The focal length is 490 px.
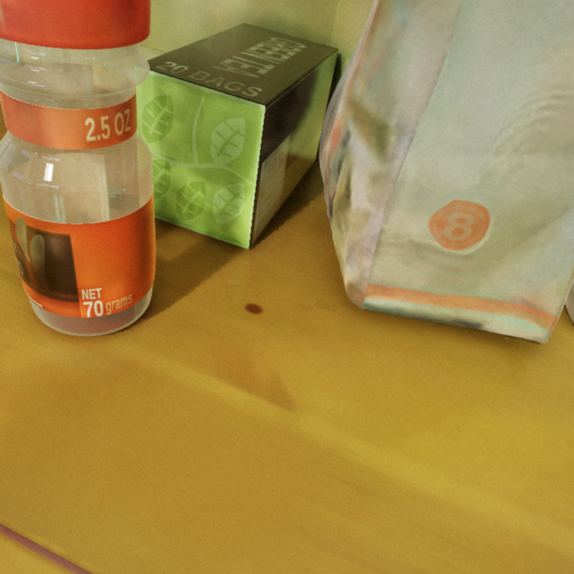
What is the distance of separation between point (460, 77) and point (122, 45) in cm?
12.2

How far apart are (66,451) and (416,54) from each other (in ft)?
0.64

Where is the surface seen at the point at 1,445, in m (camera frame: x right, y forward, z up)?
(-0.095, 0.163, -0.053)

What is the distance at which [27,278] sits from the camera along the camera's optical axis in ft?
0.60

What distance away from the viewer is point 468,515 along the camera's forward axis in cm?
17.2

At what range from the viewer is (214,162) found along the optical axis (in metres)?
0.24

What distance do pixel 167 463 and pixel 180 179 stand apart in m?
0.15

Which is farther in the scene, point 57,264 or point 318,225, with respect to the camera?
point 318,225

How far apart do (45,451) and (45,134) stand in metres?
0.10

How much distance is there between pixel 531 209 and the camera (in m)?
0.20

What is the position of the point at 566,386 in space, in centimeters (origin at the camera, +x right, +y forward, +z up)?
(13.1, 22.9, -4.7)

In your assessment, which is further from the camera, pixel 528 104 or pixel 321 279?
pixel 321 279

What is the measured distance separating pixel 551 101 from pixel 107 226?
0.16 m

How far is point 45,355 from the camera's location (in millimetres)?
194

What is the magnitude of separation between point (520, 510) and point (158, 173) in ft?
0.73

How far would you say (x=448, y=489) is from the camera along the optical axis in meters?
0.18

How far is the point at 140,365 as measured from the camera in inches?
7.78

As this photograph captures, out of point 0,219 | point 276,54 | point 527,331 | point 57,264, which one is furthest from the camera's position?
point 276,54

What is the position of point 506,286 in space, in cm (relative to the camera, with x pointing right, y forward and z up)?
(10.2, 22.6, 0.0)

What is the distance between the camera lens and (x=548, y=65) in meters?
0.17

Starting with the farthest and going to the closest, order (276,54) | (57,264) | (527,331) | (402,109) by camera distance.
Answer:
(276,54), (527,331), (402,109), (57,264)

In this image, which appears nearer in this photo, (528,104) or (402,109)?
(528,104)

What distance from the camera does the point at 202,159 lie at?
0.24 meters
